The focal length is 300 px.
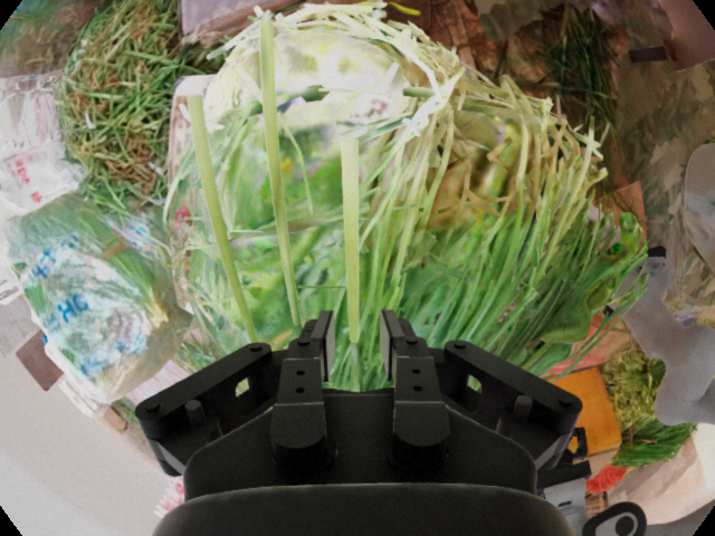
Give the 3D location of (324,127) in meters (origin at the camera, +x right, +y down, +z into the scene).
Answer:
(-0.015, -0.062, 0.120)

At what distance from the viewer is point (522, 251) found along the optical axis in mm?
173

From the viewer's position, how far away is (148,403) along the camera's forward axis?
0.208ft

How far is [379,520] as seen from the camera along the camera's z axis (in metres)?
0.02

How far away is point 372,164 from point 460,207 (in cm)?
5.2

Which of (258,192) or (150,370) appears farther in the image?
(150,370)

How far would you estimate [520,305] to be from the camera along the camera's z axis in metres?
0.19

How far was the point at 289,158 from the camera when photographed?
128 mm

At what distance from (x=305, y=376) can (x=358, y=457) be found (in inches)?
1.18

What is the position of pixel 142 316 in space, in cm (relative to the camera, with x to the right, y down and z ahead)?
(-50.3, 11.4, 55.8)

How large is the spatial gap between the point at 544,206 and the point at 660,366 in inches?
40.11

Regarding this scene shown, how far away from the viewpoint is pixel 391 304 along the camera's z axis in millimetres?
180

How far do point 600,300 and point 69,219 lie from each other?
1008mm

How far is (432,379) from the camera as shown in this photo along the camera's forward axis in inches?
3.06

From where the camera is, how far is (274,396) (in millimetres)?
108

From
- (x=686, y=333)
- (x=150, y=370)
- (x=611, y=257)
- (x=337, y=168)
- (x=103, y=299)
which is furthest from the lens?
(x=150, y=370)

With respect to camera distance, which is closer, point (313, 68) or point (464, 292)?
point (313, 68)
